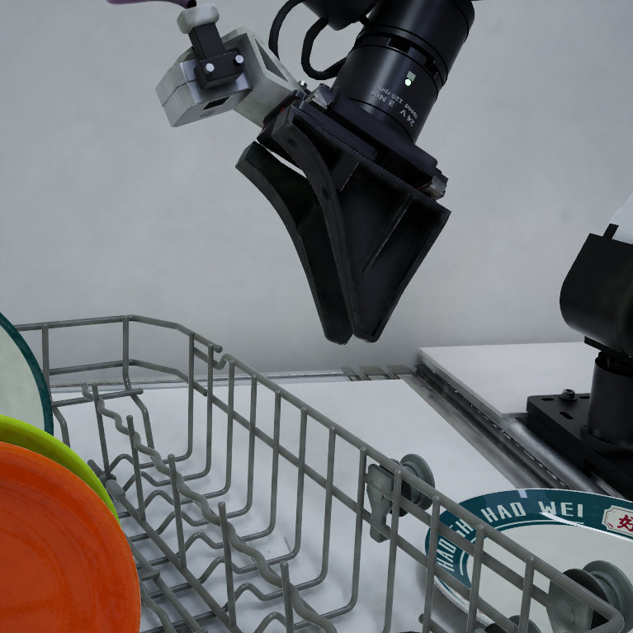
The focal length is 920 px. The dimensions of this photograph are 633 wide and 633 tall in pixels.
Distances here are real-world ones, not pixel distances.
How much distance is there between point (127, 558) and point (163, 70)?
0.561 meters

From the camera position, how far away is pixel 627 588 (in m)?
0.354

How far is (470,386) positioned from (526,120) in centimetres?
28.2

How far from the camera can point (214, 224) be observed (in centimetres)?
86.2

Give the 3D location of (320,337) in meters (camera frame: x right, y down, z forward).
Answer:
(0.004, 0.021, 0.921)

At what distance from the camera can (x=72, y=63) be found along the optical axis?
0.791 m

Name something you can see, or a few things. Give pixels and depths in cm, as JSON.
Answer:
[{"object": "dish rack", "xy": [583, 603], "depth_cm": 34.4}]

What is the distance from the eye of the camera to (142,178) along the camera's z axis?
833 mm

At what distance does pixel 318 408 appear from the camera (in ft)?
2.542

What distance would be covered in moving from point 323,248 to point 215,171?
35.7 cm

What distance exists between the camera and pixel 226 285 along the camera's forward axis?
0.881m

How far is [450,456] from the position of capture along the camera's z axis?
2.270 feet

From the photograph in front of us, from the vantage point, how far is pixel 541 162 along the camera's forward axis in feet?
3.055

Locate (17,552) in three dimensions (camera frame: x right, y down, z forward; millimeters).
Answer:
(-111, 88, 341)

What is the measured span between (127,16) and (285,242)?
0.812ft

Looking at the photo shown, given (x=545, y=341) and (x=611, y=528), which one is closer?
(x=611, y=528)

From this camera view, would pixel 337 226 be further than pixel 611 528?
No

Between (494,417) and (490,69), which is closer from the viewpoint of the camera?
(494,417)
